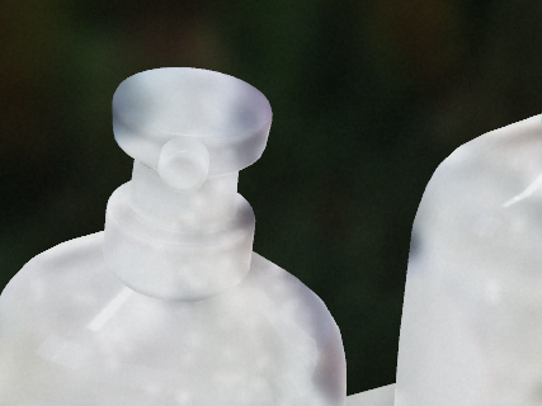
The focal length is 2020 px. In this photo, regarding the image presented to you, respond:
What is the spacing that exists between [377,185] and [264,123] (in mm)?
211

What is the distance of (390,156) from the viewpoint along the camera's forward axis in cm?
65.6

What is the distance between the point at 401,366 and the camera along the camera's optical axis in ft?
1.922

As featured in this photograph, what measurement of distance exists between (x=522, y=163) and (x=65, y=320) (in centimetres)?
14.6

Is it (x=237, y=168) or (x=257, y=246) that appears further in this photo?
(x=257, y=246)

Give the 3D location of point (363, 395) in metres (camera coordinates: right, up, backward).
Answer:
(0.028, -0.059, -0.618)

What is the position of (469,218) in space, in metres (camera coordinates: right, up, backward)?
(0.053, -0.004, -0.545)

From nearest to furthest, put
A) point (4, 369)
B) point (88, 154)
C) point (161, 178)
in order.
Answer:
point (161, 178), point (4, 369), point (88, 154)

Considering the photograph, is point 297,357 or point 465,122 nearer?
point 297,357

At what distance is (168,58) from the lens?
586 mm

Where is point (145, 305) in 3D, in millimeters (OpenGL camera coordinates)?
(-29, -24, -464)

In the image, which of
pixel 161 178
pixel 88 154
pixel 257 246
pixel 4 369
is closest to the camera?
pixel 161 178

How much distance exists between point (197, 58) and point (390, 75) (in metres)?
0.076

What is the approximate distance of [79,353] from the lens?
462 mm

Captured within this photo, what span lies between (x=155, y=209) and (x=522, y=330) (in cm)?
13.6

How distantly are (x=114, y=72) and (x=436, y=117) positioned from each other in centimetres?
12.8

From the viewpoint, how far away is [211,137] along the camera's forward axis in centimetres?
44.2

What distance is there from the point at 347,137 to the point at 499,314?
0.368 feet

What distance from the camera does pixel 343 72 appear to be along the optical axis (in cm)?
62.7

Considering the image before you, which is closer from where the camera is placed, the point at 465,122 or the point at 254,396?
the point at 254,396

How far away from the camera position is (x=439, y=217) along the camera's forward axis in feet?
1.815

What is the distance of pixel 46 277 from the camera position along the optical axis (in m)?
0.476

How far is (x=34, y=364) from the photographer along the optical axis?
0.466 m
